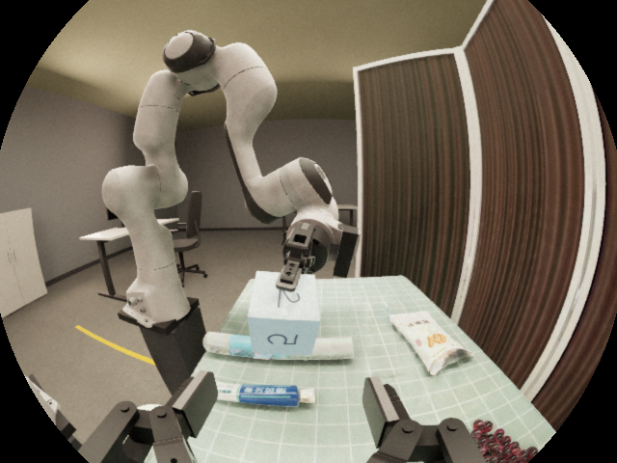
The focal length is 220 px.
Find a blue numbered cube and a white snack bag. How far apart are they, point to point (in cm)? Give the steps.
Blue numbered cube: at (276, 322), depth ≈ 19.5 cm
White snack bag: at (438, 351), depth ≈ 31.4 cm
Gap in the image plane ≈ 30.2 cm
Depth gap = 31.4 − 19.5 = 11.9 cm
Total distance = √(gap in the image plane² + depth gap²) = √(30.2² + 11.9²) = 32.5 cm
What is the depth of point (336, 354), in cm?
36.1
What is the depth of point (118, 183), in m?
0.32
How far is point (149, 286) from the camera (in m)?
0.42
